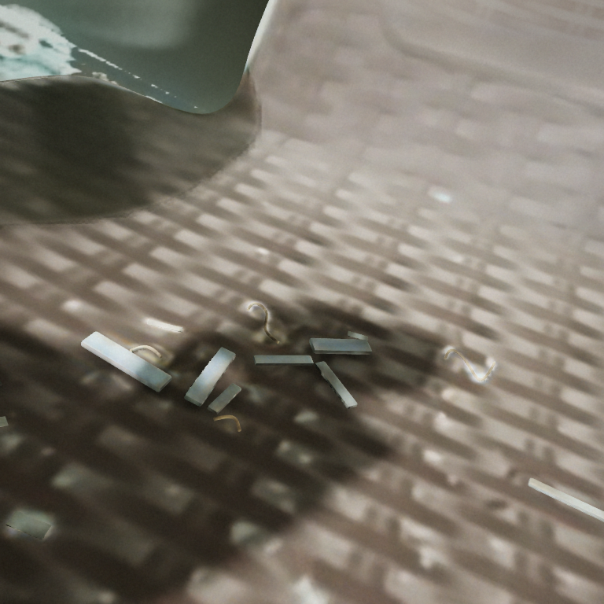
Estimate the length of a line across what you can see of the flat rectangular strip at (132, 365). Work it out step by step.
True size: about 2.9 cm
Opposite edges: (86, 337), (166, 385)
Apparent size = sqrt((166 - 86)^2 + (385 - 337)^2) = 93 px
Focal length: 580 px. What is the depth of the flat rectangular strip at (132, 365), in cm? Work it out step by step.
Depth = focal length * true size / apparent size = 580 * 2.9 / 93 = 18.1 cm
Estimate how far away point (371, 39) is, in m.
0.30
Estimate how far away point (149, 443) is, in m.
0.16
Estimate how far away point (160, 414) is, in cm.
16.9
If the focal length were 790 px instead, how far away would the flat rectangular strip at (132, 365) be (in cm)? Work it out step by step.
Depth = focal length * true size / apparent size = 790 * 2.9 / 93 = 24.6 cm
